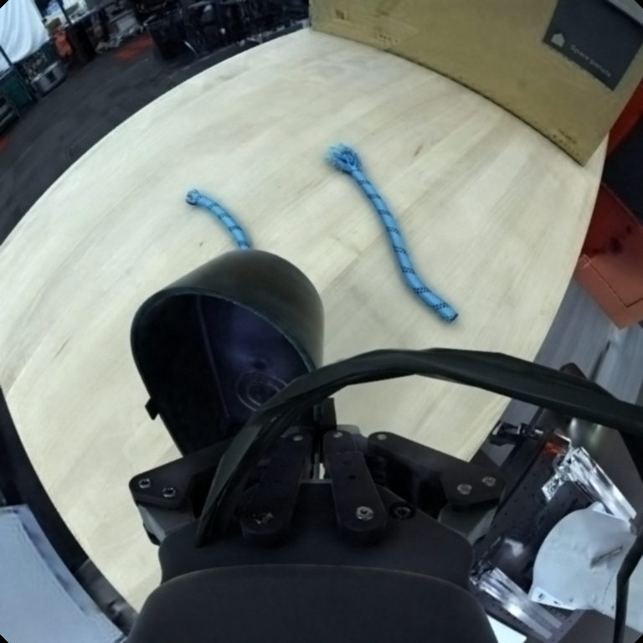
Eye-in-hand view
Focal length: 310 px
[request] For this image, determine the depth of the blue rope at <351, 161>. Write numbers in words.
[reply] Three hundred sixty-five millimetres
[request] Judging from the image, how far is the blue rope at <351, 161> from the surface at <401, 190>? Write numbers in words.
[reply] Seventy-six millimetres
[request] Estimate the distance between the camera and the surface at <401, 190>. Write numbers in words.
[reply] Three hundred seventy-one millimetres
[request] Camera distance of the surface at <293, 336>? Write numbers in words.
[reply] One hundred twelve millimetres
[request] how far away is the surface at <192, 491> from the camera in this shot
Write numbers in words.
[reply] Ninety-one millimetres
